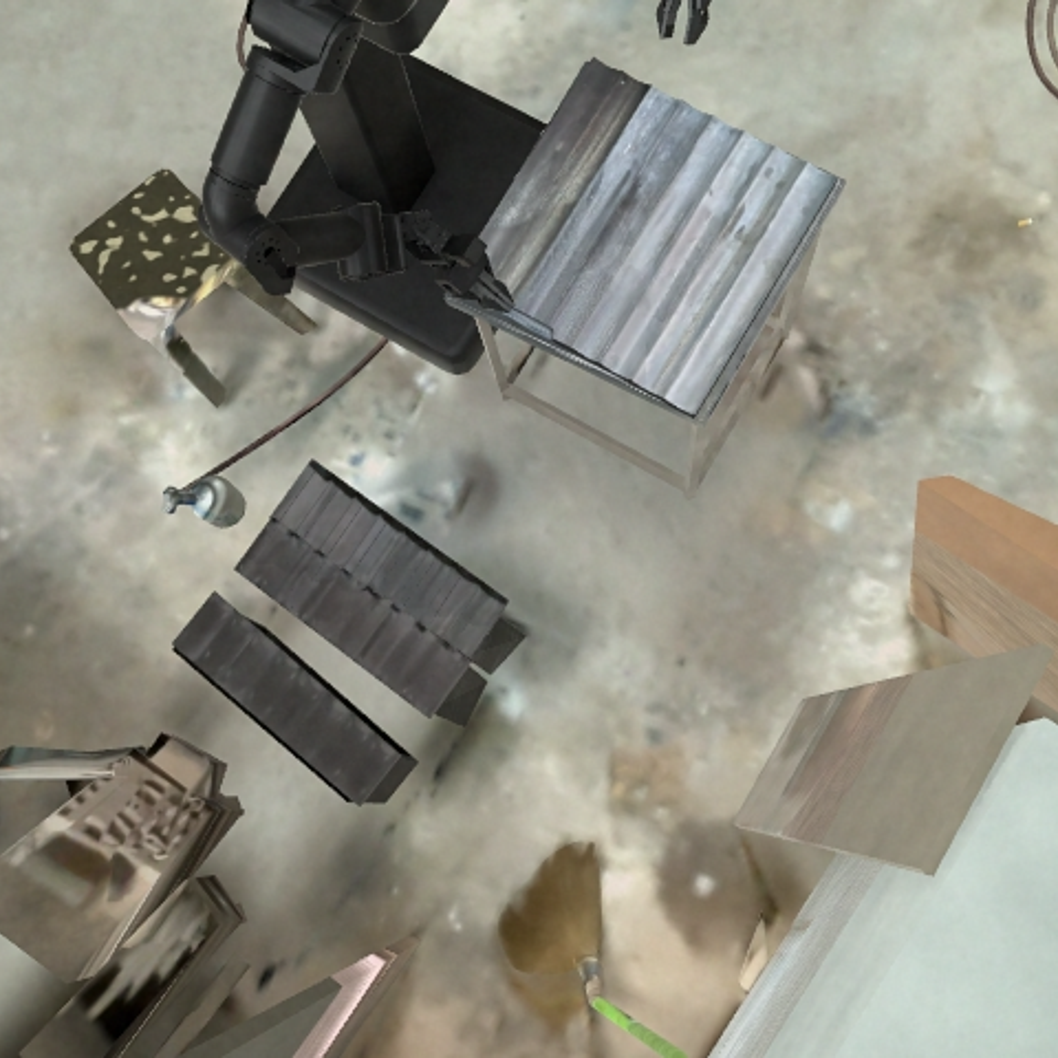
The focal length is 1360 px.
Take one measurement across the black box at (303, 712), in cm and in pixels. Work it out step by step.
Real size ≈ 55.6 cm
Endpoints: (194, 617), (394, 791)
Apparent size = √((394 - 194)² + (791 - 617)²) = 265 px
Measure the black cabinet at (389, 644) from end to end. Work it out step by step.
Real size ≈ 58.1 cm
Endpoints: (253, 542), (473, 707)
Apparent size = √((473 - 253)² + (707 - 542)²) = 275 px
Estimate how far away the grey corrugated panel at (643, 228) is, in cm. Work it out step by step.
Real size ≈ 48.7 cm
Endpoints: (527, 158), (764, 301)
Apparent size = √((764 - 527)² + (301 - 158)²) = 277 px
Depth = focal length · real size / apparent size = 1360 · 48.7 / 277 = 239.1 cm
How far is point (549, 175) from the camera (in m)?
2.393
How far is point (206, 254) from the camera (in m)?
2.781
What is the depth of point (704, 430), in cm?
246.3
